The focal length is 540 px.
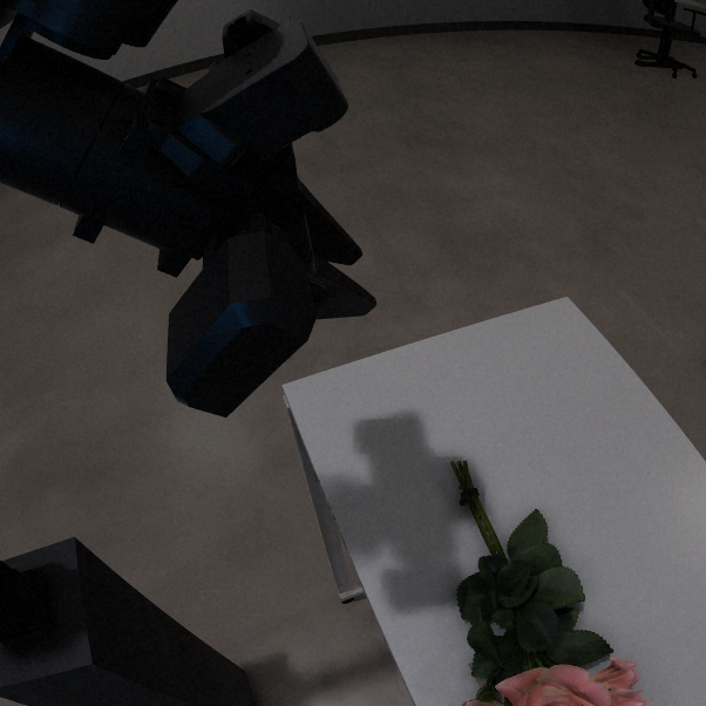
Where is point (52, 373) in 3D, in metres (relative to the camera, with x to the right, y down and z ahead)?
(-1.062, 0.049, 1.703)

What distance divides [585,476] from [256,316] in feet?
1.467

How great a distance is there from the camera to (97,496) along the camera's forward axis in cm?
135.4

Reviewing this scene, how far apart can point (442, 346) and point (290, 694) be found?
2.784 ft

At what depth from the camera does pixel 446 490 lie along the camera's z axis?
50.1 cm

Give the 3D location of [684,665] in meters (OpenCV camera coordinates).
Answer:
(0.293, 0.269, 0.353)

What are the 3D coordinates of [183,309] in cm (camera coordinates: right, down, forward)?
(-6.3, -1.7, 19.3)

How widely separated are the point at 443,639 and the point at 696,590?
0.250 metres

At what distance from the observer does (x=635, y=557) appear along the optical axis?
1.419 ft

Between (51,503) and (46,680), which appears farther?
(51,503)

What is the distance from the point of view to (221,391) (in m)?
0.185

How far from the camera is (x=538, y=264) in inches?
75.52

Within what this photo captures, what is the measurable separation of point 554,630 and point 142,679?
440mm

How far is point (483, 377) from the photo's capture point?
59.6cm

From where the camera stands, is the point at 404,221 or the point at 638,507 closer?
the point at 638,507

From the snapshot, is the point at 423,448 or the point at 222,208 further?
the point at 423,448

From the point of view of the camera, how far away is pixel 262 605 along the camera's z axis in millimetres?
1130

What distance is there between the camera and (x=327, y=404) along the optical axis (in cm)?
58.4

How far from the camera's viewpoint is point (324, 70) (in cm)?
17.6

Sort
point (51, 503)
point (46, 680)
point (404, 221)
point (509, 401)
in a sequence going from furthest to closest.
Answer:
1. point (404, 221)
2. point (51, 503)
3. point (509, 401)
4. point (46, 680)

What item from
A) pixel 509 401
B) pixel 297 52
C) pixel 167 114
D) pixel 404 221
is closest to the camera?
pixel 297 52

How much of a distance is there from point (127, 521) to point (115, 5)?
1.386 meters

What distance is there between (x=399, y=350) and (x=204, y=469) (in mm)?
945
